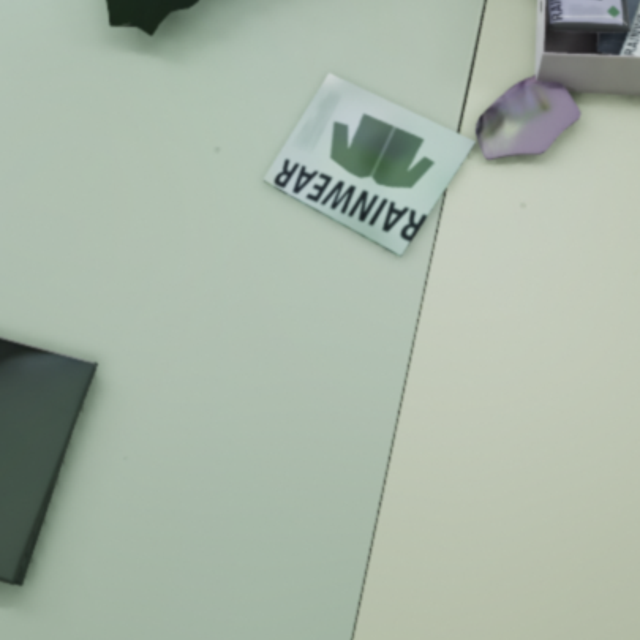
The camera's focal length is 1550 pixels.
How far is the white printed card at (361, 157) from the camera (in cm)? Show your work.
Actual size: about 25.7 cm
Opposite edges: (298, 122), (438, 200)
Size in pixels = sqrt((438 - 298)^2 + (200 - 122)^2) = 160 px
Depth = focal length * actual size / size in pixels = 1550 * 25.7 / 160 = 249.0 cm
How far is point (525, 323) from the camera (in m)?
2.301
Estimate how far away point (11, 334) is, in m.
2.303
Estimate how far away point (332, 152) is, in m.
2.442
